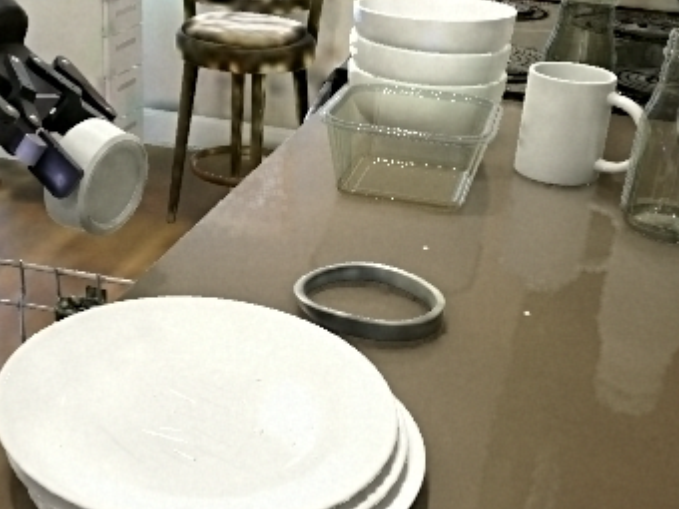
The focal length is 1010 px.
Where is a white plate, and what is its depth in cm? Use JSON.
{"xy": [206, 398], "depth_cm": 52.2}
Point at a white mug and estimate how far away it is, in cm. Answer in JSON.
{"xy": [566, 94], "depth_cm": 90.7}
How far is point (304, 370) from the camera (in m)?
0.554
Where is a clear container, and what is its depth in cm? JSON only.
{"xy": [418, 152], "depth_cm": 83.1}
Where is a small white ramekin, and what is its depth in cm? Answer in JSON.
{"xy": [100, 188], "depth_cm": 63.0}
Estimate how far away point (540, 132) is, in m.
0.932
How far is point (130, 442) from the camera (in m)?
0.481
